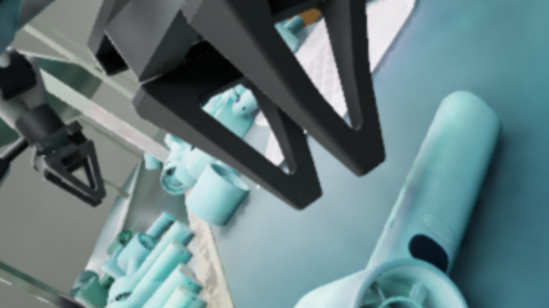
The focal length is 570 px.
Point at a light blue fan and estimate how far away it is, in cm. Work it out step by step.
Position in the image: (206, 198)
Opposite edges: (198, 181), (238, 208)
Size in pixels = sqrt((238 - 198)^2 + (208 - 181)^2) = 48 px
Physical size ≈ 5.2 cm
Depth = focal length * physical size / size in pixels = 570 * 5.2 / 48 = 61.8 cm
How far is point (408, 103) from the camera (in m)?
0.390
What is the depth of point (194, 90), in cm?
22.3
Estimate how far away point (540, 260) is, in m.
0.204
